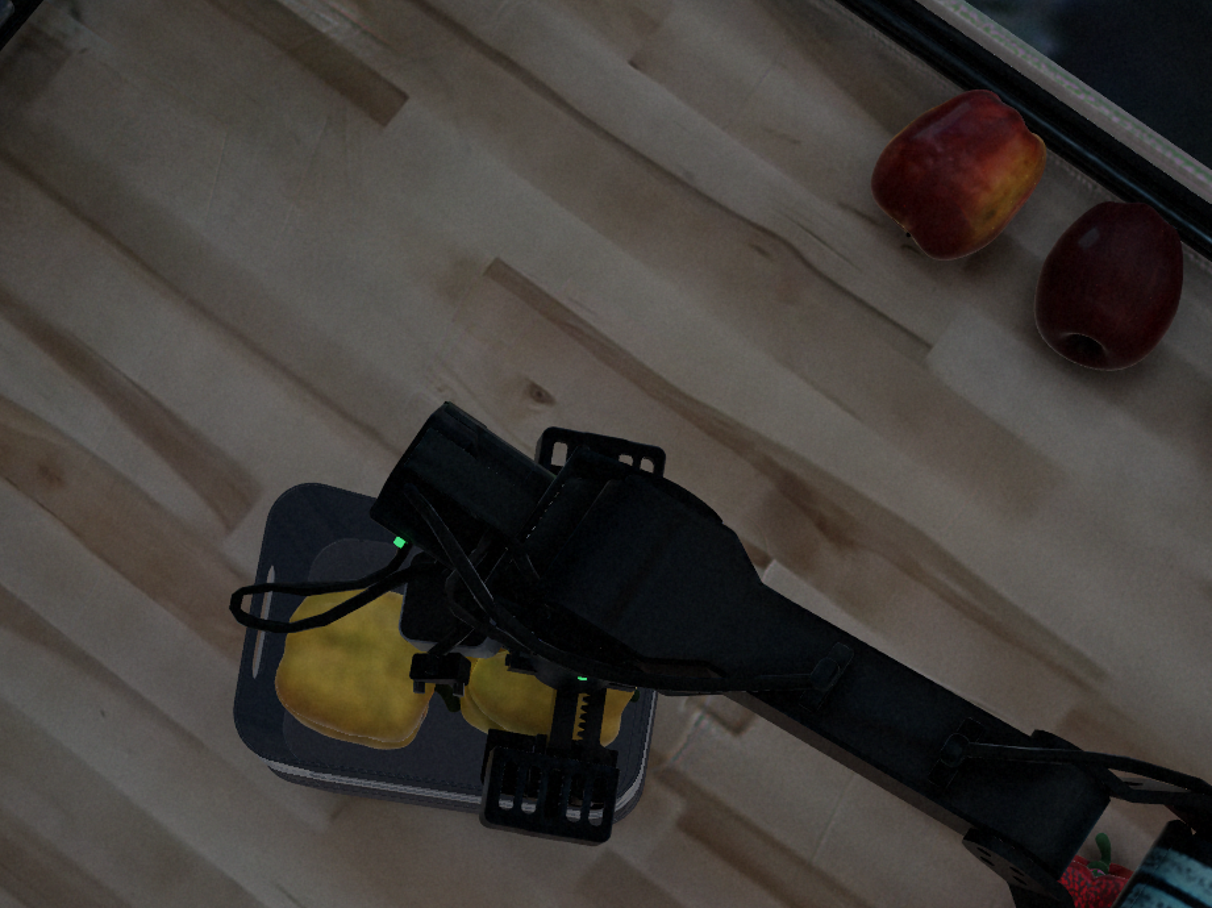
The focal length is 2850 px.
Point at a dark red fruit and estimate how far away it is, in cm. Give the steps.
Pixel: (1102, 282)
Edge pixels: (1073, 361), (1151, 206)
Apparent span = √((1151 - 1073)² + (361 - 206)²) = 174 px
Actual span ≈ 8.9 cm
Depth = focal length · actual span / apparent span = 2850 · 8.9 / 174 = 145.8 cm
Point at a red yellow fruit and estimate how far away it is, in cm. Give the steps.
Pixel: (963, 182)
Edge pixels: (902, 229), (1019, 113)
Apparent span = √((1019 - 902)² + (229 - 113)²) = 165 px
Actual span ≈ 8.4 cm
Depth = focal length · actual span / apparent span = 2850 · 8.4 / 165 = 145.1 cm
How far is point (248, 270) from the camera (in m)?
1.564
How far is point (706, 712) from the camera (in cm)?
149.7
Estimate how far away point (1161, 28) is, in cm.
244.5
